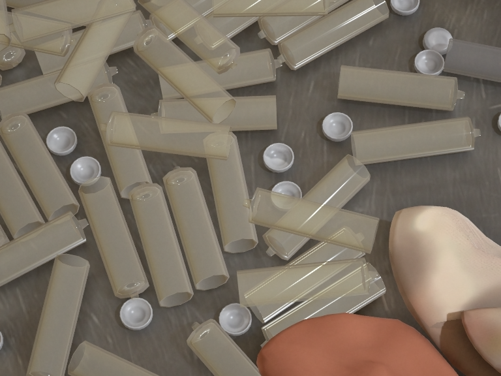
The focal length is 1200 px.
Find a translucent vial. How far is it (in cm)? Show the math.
Pixel: (300, 211)
Opposite edges: (243, 202), (375, 236)
Size in pixels = √((375 − 243)² + (236 − 202)²) = 136 px
Real size ≈ 5.4 cm
Distance from the camera = focal length × real size / size in pixels = 1200 × 5.4 / 136 = 47.6 cm
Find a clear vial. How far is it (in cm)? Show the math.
Pixel: (486, 63)
Opposite edges: (471, 77), (478, 43)
Size in pixels = √((478 − 471)² + (77 − 43)²) = 35 px
Real size ≈ 1.4 cm
Distance from the camera = focal length × real size / size in pixels = 1200 × 1.4 / 35 = 48.0 cm
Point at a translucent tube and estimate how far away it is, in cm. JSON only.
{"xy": [166, 276], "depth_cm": 46.9}
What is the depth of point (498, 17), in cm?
53.3
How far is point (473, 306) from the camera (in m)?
0.431
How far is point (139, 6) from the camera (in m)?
0.542
